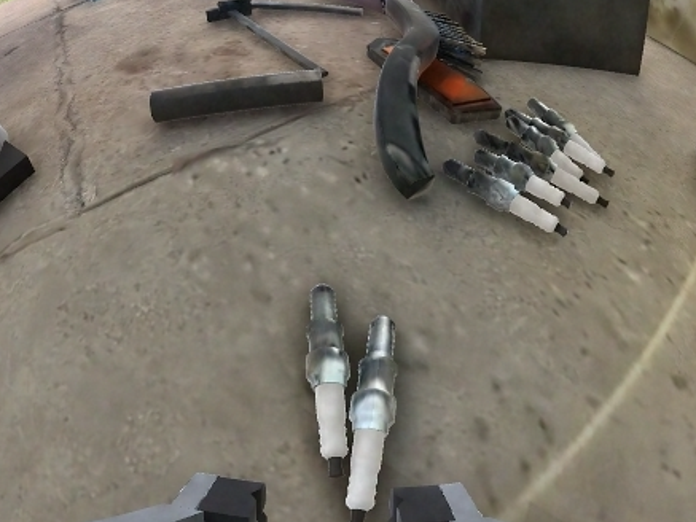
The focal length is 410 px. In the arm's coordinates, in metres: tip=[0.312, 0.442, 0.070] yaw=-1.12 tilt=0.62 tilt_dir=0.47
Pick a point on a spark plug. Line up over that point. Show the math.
Spark plug: at (379, 370)
Spot straight below the gripper: (331, 517)
Error right in the image: about 0.017 m
Error up in the image: about 0.055 m
Image right, in the arm's axes = (cos(yaw), sin(yaw)) = (cos(-1.12), sin(-1.12)) = (0.436, -0.900)
Image up, in the arm's axes = (-sin(yaw), cos(yaw)) = (0.900, 0.436)
Move = error right * image right + error up * image up = 0.017 * (0.436, -0.900) + 0.055 * (0.900, 0.436) = (0.057, 0.009) m
New position = tip + move = (0.312, 0.442) + (0.057, 0.009) = (0.369, 0.451) m
Length of the move = sqrt(0.057^2 + 0.009^2) = 0.058 m
Already lined up (within 0.02 m)? 0.058 >= 0.02, so no
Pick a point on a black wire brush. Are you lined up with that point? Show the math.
Black wire brush: at (392, 112)
Spot straight below the gripper: (331, 517)
Error right in the image: about 0.027 m
Error up in the image: about 0.208 m
Image right, in the arm's axes = (cos(yaw), sin(yaw)) = (cos(-1.12), sin(-1.12)) = (0.436, -0.900)
Image up, in the arm's axes = (-sin(yaw), cos(yaw)) = (0.900, 0.436)
Move = error right * image right + error up * image up = 0.027 * (0.436, -0.900) + 0.208 * (0.900, 0.436) = (0.199, 0.066) m
New position = tip + move = (0.312, 0.442) + (0.199, 0.066) = (0.511, 0.508) m
Length of the move = sqrt(0.199^2 + 0.066^2) = 0.210 m
Lined up (within 0.02 m)? 0.210 >= 0.02, so no
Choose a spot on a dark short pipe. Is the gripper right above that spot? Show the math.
Dark short pipe: at (249, 89)
Spot straight below the gripper: (331, 517)
Error right in the image: about -0.070 m
Error up in the image: about 0.250 m
Image right, in the arm's axes = (cos(yaw), sin(yaw)) = (cos(-1.12), sin(-1.12)) = (0.436, -0.900)
Image up, in the arm's axes = (-sin(yaw), cos(yaw)) = (0.900, 0.436)
Move = error right * image right + error up * image up = -0.070 * (0.436, -0.900) + 0.250 * (0.900, 0.436) = (0.194, 0.172) m
New position = tip + move = (0.312, 0.442) + (0.194, 0.172) = (0.506, 0.614) m
Length of the move = sqrt(0.194^2 + 0.172^2) = 0.259 m
Lined up (within 0.02 m)? 0.259 >= 0.02, so no
